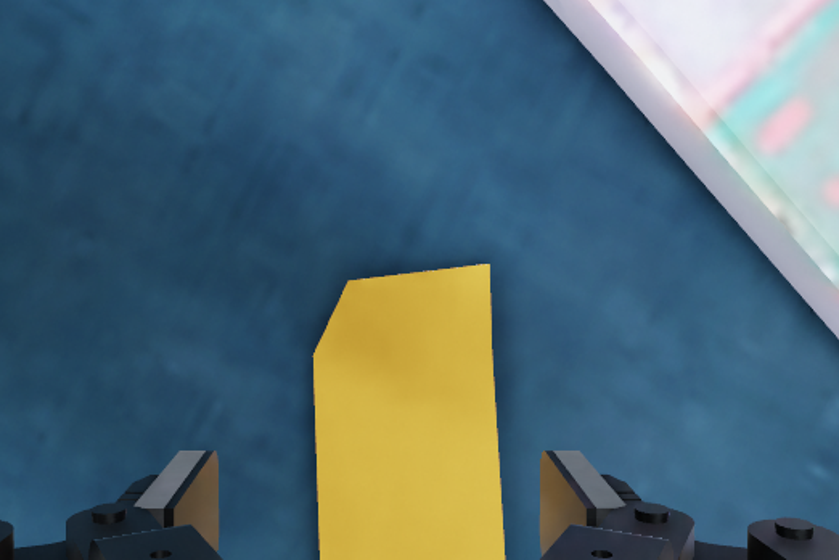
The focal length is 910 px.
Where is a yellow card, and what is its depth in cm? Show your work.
Position in the image: (405, 404)
Opposite edges: (315, 421), (495, 411)
Size in pixels = sqrt((495 - 315)^2 + (421 - 411)^2) = 180 px
Real size: about 4.9 cm
Depth = focal length * real size / size in pixels = 910 * 4.9 / 180 = 24.8 cm
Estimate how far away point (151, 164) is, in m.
0.25
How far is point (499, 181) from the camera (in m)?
0.25
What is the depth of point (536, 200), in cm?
24.7
